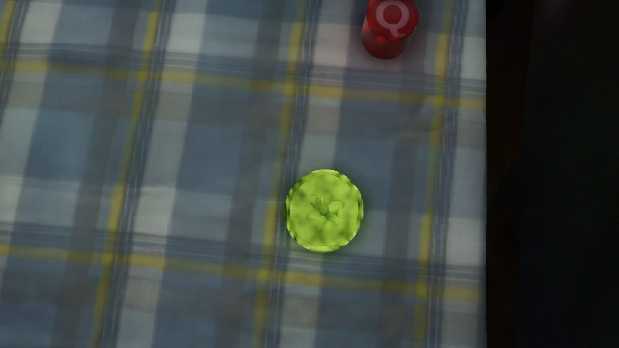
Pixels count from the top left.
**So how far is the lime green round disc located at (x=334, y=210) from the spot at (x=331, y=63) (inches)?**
3.5 inches

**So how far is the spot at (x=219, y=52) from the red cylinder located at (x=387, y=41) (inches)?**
4.0 inches

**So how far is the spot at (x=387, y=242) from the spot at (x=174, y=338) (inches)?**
5.1 inches

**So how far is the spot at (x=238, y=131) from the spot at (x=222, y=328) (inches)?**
4.4 inches

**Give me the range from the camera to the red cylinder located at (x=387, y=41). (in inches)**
11.4 inches

